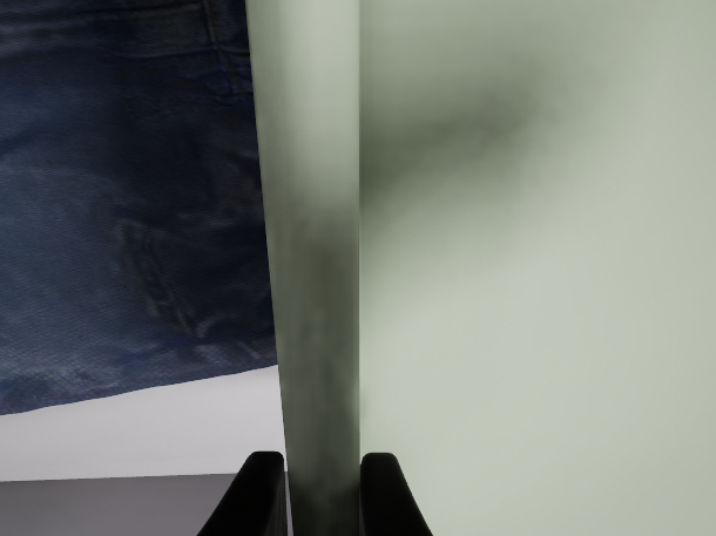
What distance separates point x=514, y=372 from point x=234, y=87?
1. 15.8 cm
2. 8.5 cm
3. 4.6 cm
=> 1. 15.8 cm
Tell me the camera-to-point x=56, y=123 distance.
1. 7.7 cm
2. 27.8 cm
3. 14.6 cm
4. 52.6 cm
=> 2. 27.8 cm
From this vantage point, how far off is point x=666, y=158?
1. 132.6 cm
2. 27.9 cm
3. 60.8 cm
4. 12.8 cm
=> 4. 12.8 cm
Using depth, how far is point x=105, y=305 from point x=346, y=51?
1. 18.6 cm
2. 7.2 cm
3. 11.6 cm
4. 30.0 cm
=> 4. 30.0 cm
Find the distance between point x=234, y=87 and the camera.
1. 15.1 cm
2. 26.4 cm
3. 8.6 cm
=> 2. 26.4 cm
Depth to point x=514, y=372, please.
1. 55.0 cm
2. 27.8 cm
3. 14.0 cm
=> 3. 14.0 cm
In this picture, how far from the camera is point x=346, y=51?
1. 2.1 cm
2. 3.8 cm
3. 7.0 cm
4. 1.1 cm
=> 3. 7.0 cm
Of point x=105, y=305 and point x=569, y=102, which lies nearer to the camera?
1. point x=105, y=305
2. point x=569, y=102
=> 2. point x=569, y=102
